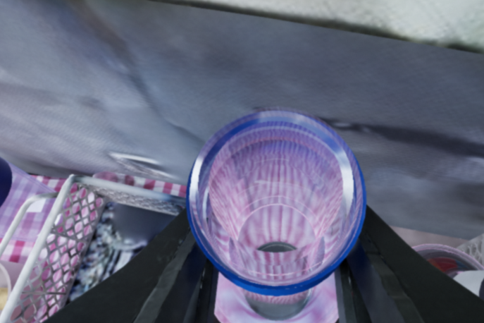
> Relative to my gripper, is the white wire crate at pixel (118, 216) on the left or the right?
That's left.
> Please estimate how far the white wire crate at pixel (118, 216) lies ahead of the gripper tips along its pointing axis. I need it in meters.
Around 0.22 metres to go.
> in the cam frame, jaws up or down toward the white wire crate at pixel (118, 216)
Down, in its own frame.
